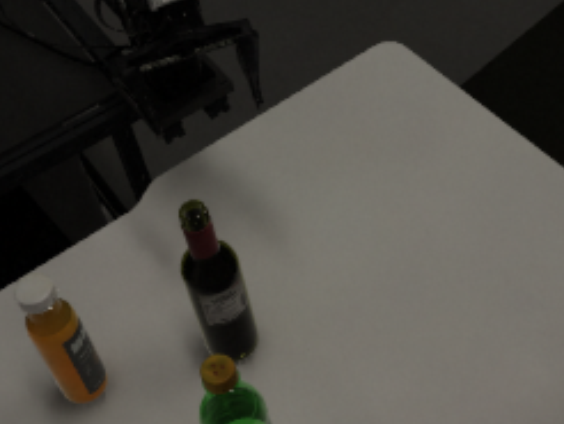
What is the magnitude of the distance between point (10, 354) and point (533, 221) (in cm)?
62.9

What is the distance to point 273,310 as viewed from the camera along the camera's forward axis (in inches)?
47.22

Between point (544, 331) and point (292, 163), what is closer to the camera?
point (544, 331)

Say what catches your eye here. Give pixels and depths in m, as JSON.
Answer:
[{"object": "orange juice bottle", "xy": [65, 358], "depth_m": 1.079}, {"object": "red wine bottle", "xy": [207, 273], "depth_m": 1.039}]

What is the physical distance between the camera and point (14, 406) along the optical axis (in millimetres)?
1164

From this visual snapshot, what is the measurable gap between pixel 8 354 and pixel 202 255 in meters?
0.32

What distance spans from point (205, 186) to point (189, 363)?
0.26 metres

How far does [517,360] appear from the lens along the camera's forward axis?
111.7cm

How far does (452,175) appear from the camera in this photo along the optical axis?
129.2 centimetres

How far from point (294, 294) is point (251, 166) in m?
0.21

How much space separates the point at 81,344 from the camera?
1.08 meters

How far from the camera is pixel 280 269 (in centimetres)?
123.5

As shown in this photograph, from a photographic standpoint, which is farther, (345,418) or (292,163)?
(292,163)

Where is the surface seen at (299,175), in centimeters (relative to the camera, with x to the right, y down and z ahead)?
(2.2, -4.6, 132.4)

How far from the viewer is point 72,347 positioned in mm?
1072

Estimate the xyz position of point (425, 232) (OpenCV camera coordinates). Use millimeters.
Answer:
(171, 25, 1242)

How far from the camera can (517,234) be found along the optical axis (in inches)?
48.11

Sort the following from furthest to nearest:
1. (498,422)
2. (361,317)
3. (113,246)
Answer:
(113,246)
(361,317)
(498,422)
